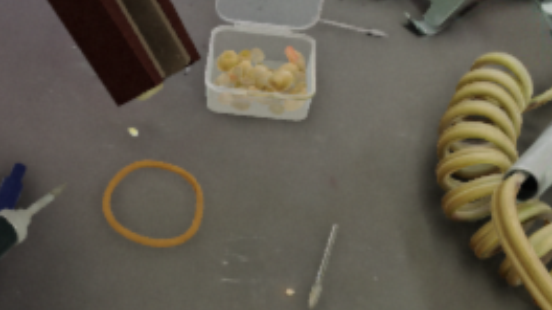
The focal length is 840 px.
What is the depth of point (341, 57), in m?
0.468
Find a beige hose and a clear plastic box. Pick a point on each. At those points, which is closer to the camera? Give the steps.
Beige hose: pixel (523, 258), depth ≈ 27.9 cm
Clear plastic box: pixel (283, 1), depth ≈ 44.6 cm
Compare the depths: 27.9 < 44.6
Closer: beige hose
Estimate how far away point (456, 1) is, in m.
0.484
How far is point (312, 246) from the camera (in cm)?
35.5
